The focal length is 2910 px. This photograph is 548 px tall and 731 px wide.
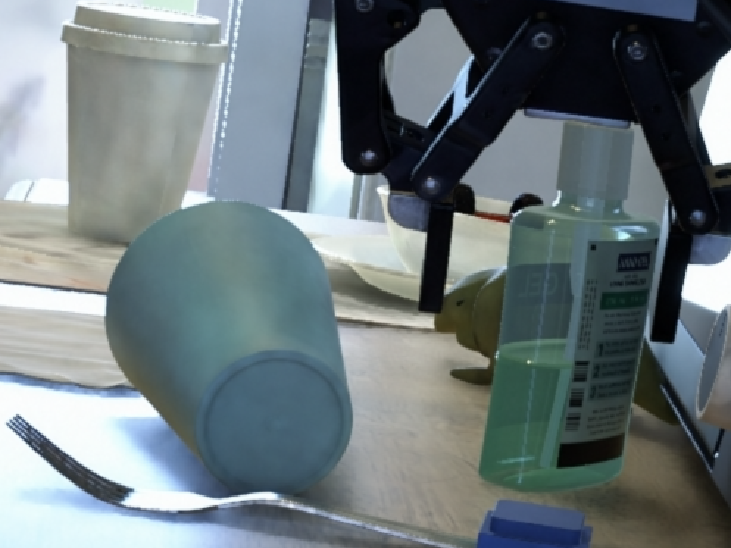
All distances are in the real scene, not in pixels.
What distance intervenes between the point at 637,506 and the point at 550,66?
334 mm

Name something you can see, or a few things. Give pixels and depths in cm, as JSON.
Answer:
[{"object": "light brown sheet", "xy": [47, 253], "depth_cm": 147.5}, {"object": "white cup", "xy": [128, 124], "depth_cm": 152.7}, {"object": "silver fork", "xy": [75, 473], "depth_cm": 98.3}, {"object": "green gel pump bottle", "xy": [592, 357], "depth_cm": 109.0}]

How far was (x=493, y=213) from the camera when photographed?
1533mm

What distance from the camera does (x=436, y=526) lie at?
101.4cm

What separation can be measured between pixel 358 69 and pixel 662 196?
1872 millimetres

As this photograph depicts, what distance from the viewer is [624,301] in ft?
3.601

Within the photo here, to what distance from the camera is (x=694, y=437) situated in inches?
44.17

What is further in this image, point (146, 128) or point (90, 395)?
point (146, 128)

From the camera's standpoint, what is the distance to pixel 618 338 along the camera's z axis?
1.100 meters

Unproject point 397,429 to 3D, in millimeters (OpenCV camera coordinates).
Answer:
(13, 63, 1172)

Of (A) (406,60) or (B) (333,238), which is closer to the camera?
(B) (333,238)

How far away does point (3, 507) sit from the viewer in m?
0.958

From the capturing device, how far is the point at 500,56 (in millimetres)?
791

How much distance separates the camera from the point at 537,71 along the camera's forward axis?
0.788 meters

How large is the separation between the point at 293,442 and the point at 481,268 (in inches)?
18.35

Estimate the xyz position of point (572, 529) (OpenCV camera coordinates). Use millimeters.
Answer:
(60, 74, 844)

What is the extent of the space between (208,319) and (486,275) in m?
0.296

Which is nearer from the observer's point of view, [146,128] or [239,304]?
[239,304]
